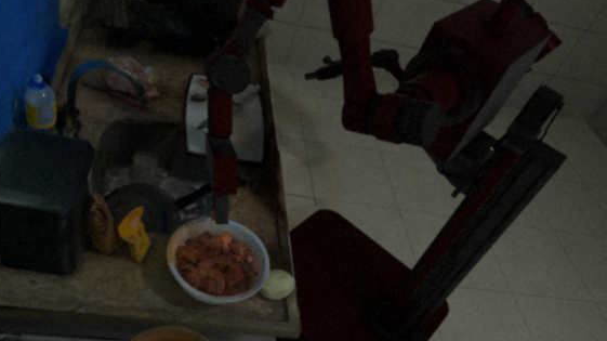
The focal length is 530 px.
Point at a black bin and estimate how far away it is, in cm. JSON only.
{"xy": [35, 194], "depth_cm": 88.2}
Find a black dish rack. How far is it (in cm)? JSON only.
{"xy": [130, 37], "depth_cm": 160.5}
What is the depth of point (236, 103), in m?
1.532
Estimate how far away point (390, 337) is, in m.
1.698
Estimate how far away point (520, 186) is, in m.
1.275
